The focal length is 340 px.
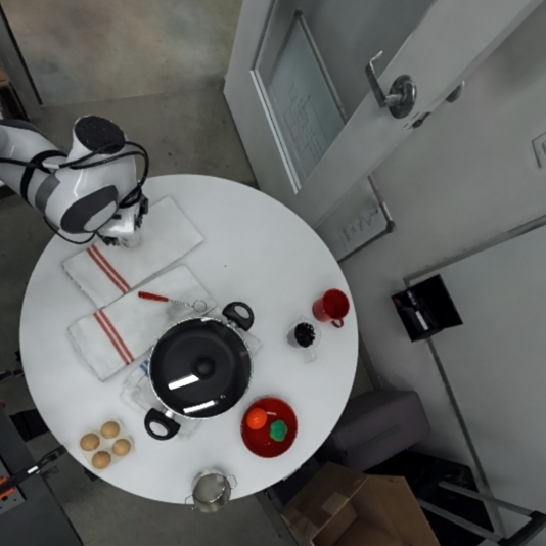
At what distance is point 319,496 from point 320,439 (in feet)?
0.70

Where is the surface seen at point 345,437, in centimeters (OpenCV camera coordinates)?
(29.3, 68.9, 126.2)

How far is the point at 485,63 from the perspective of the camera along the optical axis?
3.367ft

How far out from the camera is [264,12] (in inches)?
60.56

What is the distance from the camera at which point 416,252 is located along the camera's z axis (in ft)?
4.38

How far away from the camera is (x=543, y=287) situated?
3.103ft

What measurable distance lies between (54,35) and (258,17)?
0.97m

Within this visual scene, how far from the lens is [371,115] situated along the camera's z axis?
1.14 meters

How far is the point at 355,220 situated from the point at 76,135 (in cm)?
119.5

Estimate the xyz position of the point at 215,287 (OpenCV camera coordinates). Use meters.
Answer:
(-0.161, 0.069, 0.968)

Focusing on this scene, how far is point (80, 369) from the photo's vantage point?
0.80m

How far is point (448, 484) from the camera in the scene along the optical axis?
1.10 m

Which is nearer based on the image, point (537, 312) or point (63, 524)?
point (63, 524)

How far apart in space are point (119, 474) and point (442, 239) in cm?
121.8

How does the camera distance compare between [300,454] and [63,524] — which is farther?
[300,454]

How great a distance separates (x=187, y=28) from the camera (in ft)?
6.94
